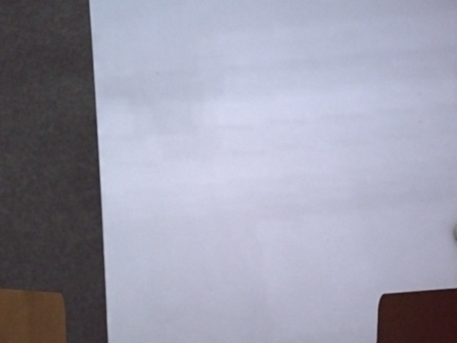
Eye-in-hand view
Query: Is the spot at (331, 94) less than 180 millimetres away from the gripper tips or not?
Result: no
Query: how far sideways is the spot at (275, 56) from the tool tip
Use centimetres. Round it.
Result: 6 centimetres right to line up with the spot at (275, 56).
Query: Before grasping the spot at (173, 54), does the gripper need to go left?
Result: yes
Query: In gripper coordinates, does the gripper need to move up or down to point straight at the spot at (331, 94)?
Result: In the end effector's frame, the vertical direction toward the spot at (331, 94) is up.
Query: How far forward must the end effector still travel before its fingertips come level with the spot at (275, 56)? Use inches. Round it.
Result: Approximately 13 inches.
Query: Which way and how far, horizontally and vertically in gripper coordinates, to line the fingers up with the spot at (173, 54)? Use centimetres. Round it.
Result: The alignment correction needed for the spot at (173, 54) in the tool frame is 3 centimetres left and 9 centimetres up.
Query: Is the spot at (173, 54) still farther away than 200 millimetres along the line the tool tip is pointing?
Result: yes
